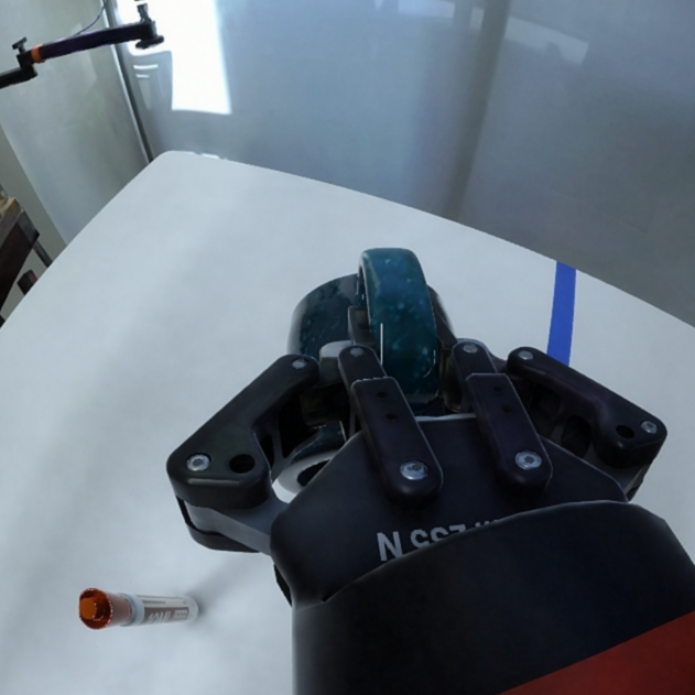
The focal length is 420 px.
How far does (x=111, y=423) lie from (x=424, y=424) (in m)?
0.28

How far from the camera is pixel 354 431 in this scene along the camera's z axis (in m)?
0.11

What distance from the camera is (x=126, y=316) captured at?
13.41 inches

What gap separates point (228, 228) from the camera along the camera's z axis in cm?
39.9

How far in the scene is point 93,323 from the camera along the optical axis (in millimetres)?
336

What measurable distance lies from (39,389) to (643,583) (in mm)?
404

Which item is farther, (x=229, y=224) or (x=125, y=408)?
(x=229, y=224)

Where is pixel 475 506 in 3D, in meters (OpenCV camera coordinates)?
(0.026, 0.033, 0.079)

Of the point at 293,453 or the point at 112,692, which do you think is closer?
the point at 293,453

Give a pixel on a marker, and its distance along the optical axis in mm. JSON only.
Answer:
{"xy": [154, 609], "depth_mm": 168}

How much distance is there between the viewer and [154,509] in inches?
10.21

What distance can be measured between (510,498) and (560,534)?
40mm

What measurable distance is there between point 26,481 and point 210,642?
0.19 meters

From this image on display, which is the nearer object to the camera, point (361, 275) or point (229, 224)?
point (361, 275)

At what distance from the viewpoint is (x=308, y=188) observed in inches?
17.11

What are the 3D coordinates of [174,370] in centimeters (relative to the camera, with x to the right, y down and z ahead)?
(-13.8, 1.8, 31.6)

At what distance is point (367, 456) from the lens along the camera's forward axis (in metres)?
0.09

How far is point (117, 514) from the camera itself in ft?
0.83
